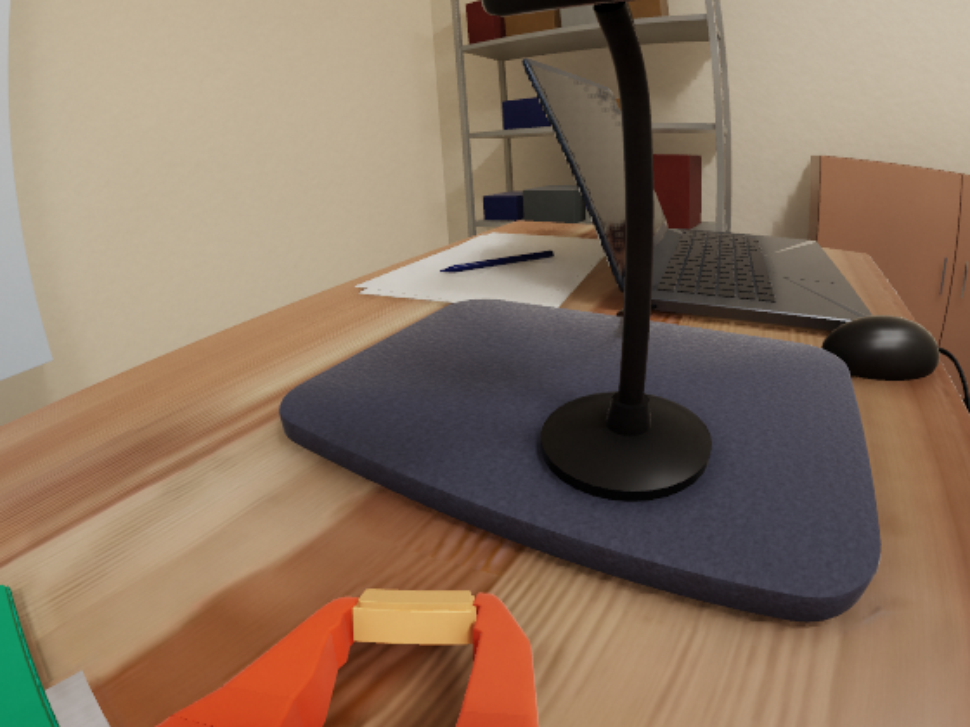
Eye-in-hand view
the mouse @ <887, 338> L-R distance from jaws (centimeters): right by 29.7
forward distance from the gripper tips along the approach axis to the mouse @ <887, 338> (centimeters): 11.7
